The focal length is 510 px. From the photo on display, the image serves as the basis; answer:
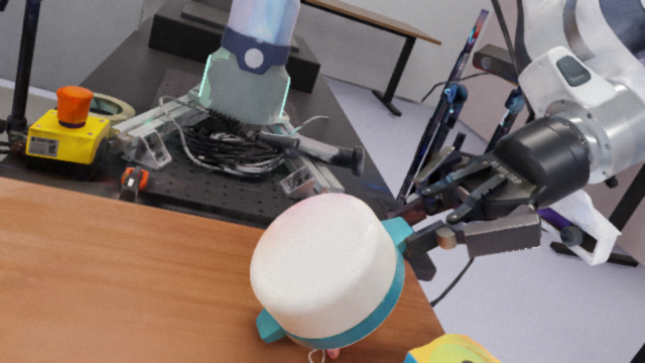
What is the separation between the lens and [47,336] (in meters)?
0.372

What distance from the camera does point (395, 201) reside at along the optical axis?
939 mm

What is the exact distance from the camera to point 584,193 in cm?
46.6

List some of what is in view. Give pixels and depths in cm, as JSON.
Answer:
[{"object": "bar clamp", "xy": [128, 186], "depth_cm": 58.9}, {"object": "yellow stop box", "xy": [83, 136], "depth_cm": 63.4}]

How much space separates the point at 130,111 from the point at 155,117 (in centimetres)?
7.3

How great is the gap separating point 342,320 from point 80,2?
1340 millimetres

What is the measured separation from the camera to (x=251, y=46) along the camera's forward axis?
83.4cm

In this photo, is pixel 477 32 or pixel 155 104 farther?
pixel 155 104

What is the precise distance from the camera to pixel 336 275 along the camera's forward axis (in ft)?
1.235

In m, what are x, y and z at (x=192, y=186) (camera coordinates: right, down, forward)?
(-0.181, 0.006, 0.711)

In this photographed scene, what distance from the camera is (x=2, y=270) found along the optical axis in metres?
0.413

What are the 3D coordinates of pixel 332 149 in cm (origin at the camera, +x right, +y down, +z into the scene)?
(1.6, -5.2, 82.9)

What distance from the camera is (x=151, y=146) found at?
73.0 centimetres

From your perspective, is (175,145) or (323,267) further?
(175,145)

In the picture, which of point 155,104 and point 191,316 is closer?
point 191,316

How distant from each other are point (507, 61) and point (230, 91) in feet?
1.458

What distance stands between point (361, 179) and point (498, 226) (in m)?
0.576

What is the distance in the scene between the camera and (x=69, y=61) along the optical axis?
1445 millimetres
